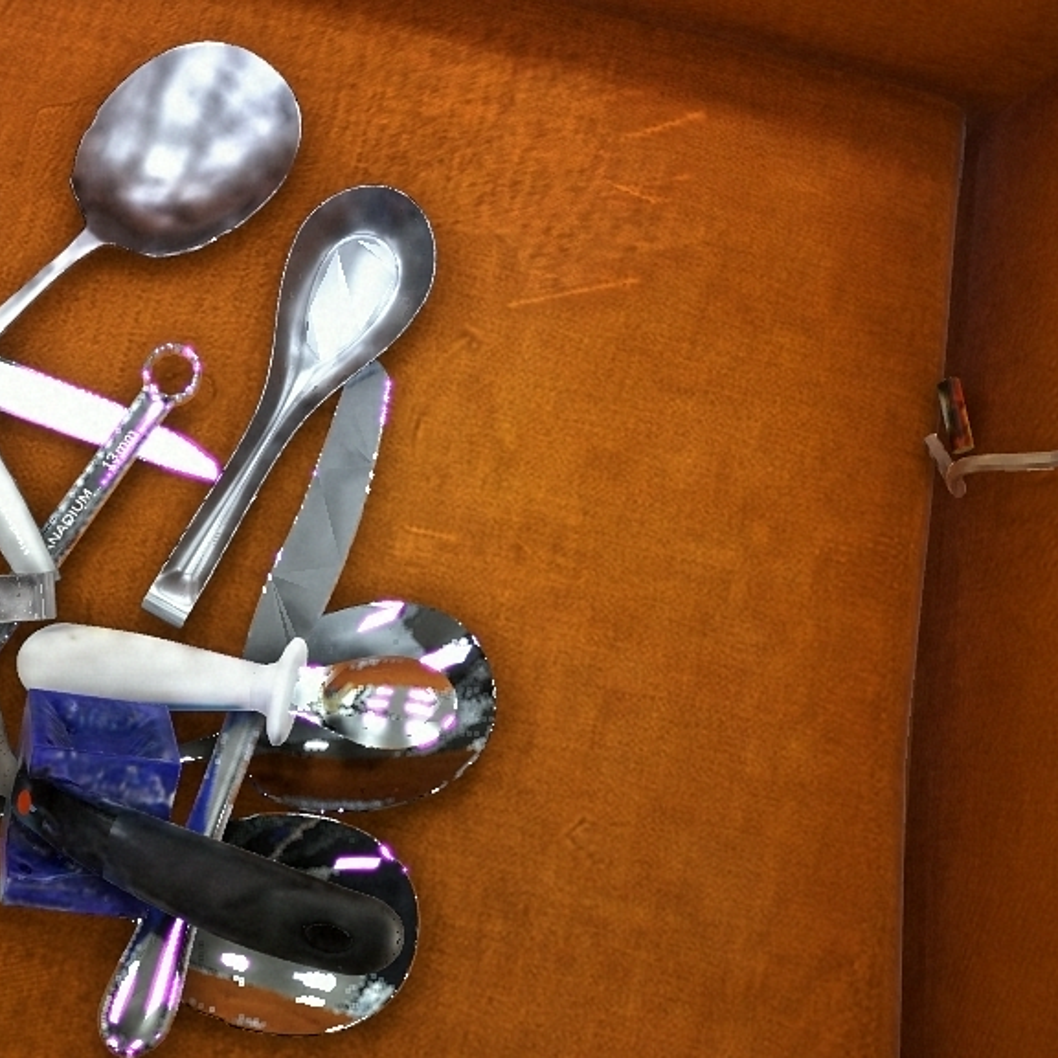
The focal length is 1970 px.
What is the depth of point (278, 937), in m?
0.515
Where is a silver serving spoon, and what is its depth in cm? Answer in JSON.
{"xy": [184, 180], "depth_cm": 63.9}
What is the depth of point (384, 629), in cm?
59.3
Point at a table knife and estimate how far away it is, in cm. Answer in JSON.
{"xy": [292, 583], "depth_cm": 59.2}
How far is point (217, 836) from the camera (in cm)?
55.9
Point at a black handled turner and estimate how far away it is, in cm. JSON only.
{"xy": [100, 794], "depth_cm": 52.6}
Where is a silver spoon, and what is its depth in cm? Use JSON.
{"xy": [392, 259], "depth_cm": 62.5}
